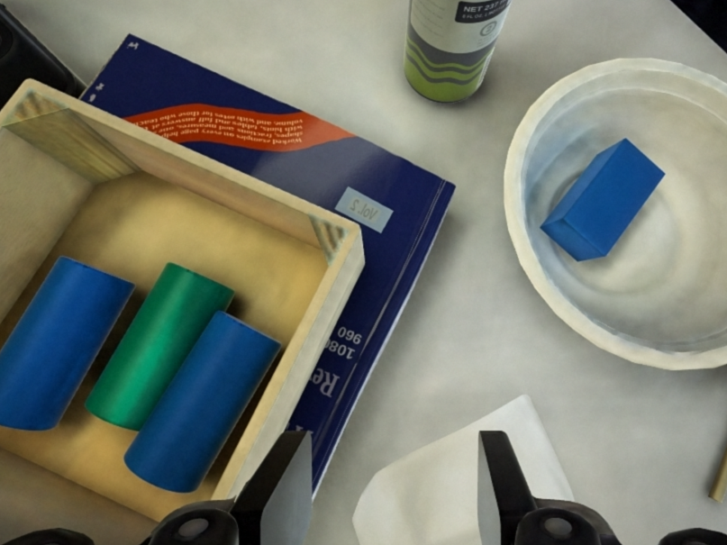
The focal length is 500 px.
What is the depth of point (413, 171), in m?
0.249
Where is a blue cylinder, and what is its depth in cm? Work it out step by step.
Location: (220, 368)
Edges: (169, 385), (235, 425)
Size in the image = √((235 - 169)² + (425 - 385)²) = 77 px
Actual size ≈ 2.8 cm
Depth = focal length × actual size / size in the image = 500 × 2.8 / 77 = 18.2 cm
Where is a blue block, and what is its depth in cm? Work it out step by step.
Location: (613, 201)
Edges: (565, 251), (642, 153)
Size in the image = √((642 - 565)² + (251 - 153)²) = 125 px
Actual size ≈ 6.6 cm
Depth = focal length × actual size / size in the image = 500 × 6.6 / 125 = 26.4 cm
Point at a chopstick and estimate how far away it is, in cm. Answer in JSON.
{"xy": [717, 493], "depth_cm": 25.5}
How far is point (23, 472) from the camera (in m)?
0.185
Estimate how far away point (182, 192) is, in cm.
23.0
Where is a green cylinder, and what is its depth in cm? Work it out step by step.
Location: (155, 363)
Edges: (127, 331), (182, 363)
Size in the image = √((182 - 127)² + (363 - 331)²) = 64 px
Actual size ≈ 2.5 cm
Depth = focal length × actual size / size in the image = 500 × 2.5 / 64 = 19.5 cm
